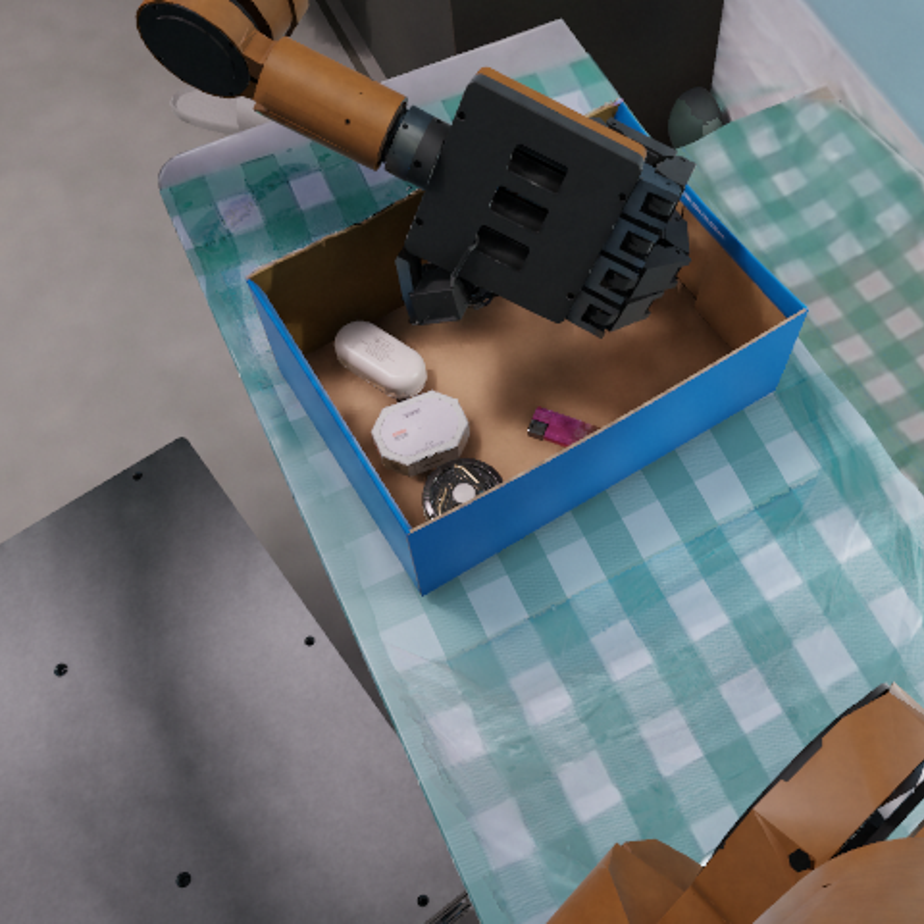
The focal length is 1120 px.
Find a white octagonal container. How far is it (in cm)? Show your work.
Location: (403, 428)
Opposite edges: (377, 450), (464, 415)
Span in pixels = √((464 − 377)² + (450 − 415)²) = 94 px
Physical span ≈ 6.8 cm
Distance = focal length × physical span ÷ span in pixels = 1120 × 6.8 ÷ 94 = 81.0 cm
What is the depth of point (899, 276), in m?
1.351
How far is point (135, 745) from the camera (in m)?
1.001
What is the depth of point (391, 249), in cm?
83.6
